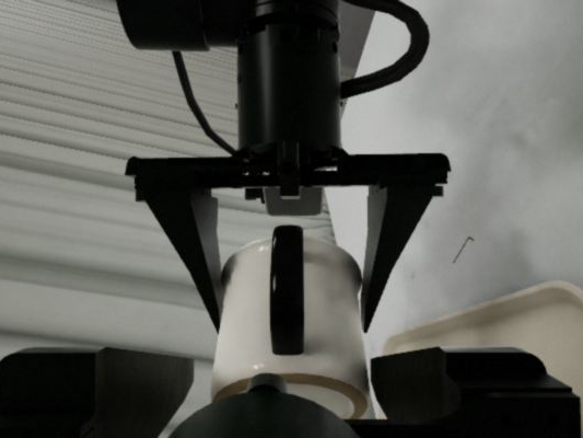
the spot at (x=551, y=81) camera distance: 10.5 inches
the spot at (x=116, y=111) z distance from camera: 39.0 inches
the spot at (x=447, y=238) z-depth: 14.0 inches
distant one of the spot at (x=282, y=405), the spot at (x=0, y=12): the spot at (x=0, y=12)
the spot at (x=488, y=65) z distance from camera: 13.6 inches
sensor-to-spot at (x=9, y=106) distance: 34.0 inches
